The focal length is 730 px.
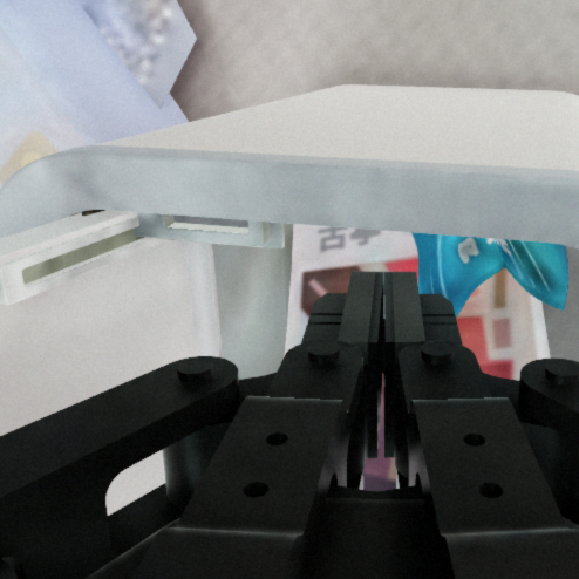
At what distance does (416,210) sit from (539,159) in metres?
0.03

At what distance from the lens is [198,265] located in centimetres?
17.2

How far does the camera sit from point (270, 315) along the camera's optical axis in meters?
0.29

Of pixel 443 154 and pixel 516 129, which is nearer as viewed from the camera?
pixel 443 154

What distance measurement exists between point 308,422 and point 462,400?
0.02m

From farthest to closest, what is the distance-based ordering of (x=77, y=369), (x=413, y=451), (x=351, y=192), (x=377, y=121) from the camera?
(x=377, y=121) > (x=77, y=369) > (x=351, y=192) > (x=413, y=451)

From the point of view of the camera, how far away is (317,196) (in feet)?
0.41

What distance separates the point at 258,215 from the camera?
129 millimetres

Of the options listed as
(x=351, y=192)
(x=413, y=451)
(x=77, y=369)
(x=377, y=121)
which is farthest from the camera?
(x=377, y=121)

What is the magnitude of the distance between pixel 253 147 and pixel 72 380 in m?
0.06

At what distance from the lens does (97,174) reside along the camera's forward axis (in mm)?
138

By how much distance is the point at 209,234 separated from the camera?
0.474 ft

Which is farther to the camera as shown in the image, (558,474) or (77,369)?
(77,369)

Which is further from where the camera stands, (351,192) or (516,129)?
(516,129)

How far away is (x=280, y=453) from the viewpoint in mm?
81

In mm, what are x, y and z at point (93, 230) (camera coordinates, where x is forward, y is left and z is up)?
(140, 35, 11)

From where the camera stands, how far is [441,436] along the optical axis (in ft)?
0.27

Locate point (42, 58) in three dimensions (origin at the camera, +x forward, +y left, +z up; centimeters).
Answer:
(25.3, 8.0, 7.7)

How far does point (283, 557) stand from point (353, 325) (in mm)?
66

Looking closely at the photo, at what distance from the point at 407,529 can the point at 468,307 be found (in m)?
0.18

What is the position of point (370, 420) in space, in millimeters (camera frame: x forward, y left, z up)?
(123, -14, -22)

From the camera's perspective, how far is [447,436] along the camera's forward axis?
0.08m

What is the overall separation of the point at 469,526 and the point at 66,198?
0.10 m
